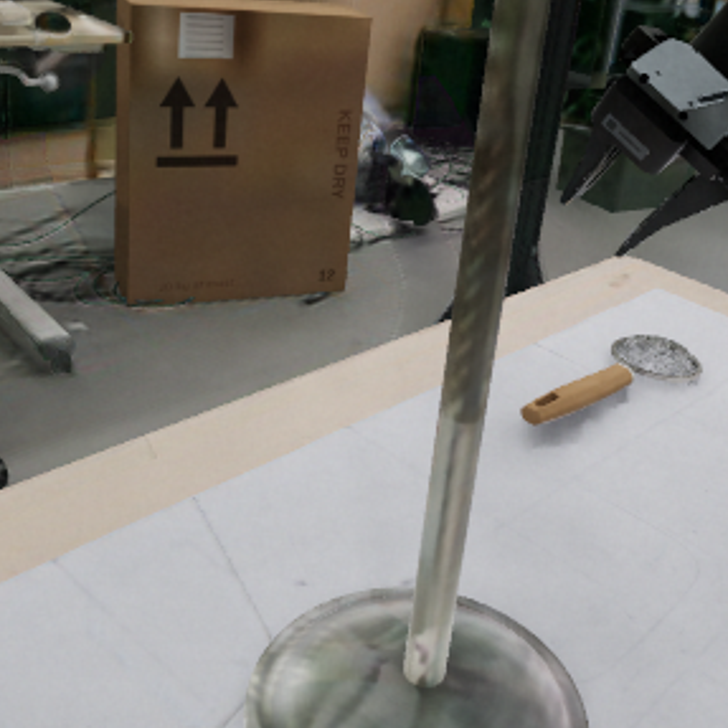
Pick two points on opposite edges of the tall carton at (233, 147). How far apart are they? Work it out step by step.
True size ≈ 51.6 cm
Edges: (116, 146), (357, 150)
Apparent size = √((357 − 116)² + (150 − 146)²) = 241 px
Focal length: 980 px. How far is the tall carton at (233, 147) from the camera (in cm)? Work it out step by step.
Depth = focal length × true size / apparent size = 980 × 51.6 / 241 = 209.8 cm
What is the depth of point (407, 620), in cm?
45.0
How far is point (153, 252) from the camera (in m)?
2.10
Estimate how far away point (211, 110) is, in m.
2.04
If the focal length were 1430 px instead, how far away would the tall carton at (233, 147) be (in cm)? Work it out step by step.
Depth = focal length × true size / apparent size = 1430 × 51.6 / 241 = 306.2 cm
